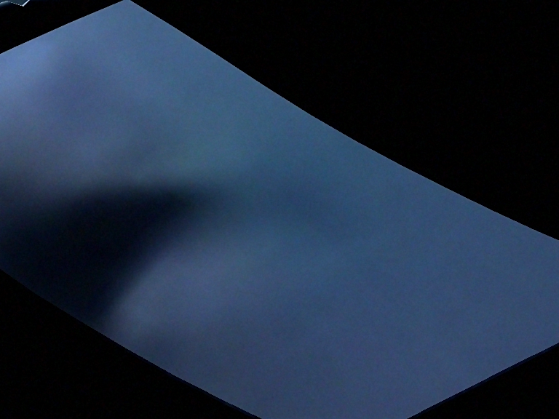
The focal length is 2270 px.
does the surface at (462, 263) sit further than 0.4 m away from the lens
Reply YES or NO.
YES
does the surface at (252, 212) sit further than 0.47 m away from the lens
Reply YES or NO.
YES
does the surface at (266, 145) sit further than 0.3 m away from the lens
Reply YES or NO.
YES
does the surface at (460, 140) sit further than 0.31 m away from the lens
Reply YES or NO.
YES
